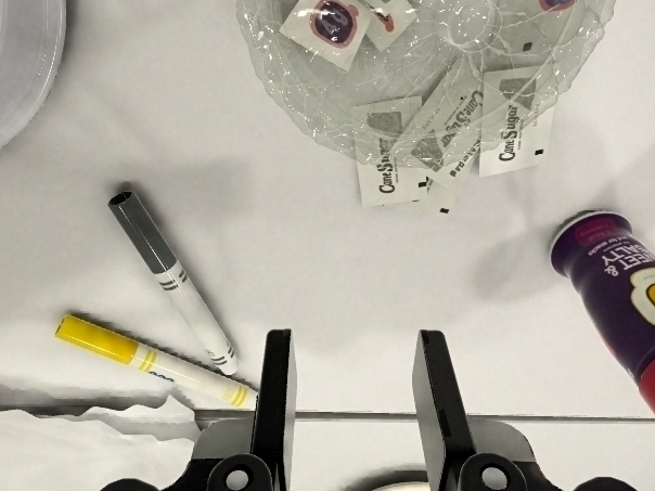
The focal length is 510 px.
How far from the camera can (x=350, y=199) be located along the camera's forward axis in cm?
27.7

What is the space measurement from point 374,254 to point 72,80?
178 mm

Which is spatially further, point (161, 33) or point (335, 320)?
point (335, 320)

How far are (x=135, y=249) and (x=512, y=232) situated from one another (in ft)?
0.714

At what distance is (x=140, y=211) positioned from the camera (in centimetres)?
26.0

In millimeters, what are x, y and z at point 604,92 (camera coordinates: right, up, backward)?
(138, 76, -251)

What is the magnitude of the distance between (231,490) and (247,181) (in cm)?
19.2

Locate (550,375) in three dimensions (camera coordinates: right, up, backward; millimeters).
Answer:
(166, -97, -378)

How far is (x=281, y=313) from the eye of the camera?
322 millimetres

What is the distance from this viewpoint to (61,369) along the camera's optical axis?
1.105 feet

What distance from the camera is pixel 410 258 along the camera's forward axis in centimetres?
30.4

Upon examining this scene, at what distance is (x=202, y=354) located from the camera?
339 mm

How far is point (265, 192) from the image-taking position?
271mm

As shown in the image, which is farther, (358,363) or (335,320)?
(358,363)

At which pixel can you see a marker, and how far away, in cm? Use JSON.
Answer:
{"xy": [196, 378], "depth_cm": 33.2}

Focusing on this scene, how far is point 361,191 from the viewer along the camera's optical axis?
269 millimetres

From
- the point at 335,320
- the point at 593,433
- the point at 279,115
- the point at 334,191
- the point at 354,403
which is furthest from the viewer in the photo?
the point at 593,433

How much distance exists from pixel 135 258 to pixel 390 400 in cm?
21.2
